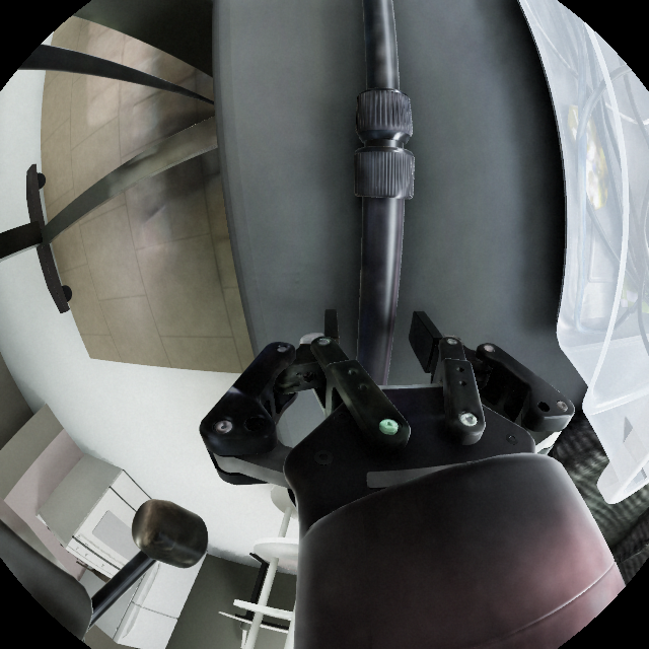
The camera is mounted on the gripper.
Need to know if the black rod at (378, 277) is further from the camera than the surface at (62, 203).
Nope
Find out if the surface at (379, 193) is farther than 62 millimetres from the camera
Yep
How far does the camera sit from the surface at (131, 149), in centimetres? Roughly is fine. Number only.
55
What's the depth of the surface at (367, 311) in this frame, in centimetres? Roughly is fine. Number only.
16
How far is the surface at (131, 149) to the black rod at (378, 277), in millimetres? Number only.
872
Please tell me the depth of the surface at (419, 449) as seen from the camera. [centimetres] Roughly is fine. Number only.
7
